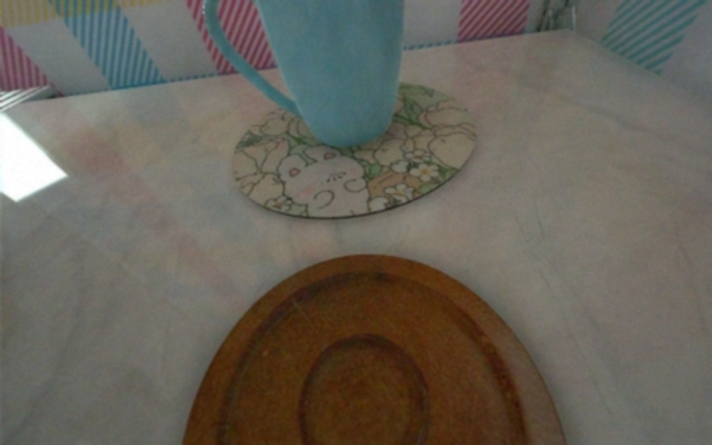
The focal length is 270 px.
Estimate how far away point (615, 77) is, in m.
0.219
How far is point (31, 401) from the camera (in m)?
0.106
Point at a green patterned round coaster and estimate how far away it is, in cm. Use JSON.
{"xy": [395, 162], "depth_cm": 17.6}
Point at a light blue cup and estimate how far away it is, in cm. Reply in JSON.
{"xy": [363, 42], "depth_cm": 13.8}
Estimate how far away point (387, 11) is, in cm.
13.6
